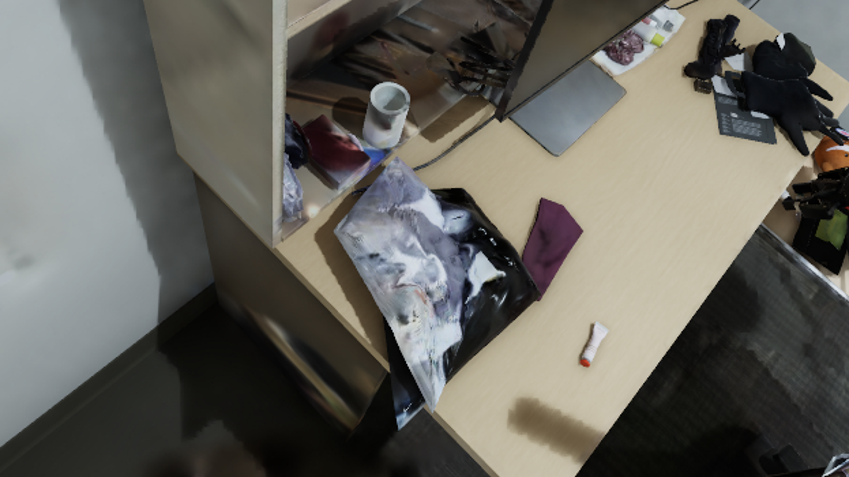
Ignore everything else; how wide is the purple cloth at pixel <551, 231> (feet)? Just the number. 0.2
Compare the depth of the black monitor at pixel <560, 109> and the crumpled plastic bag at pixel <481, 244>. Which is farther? black monitor
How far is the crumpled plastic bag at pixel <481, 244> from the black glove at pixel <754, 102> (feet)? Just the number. 2.3
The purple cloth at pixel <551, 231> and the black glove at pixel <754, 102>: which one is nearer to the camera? purple cloth
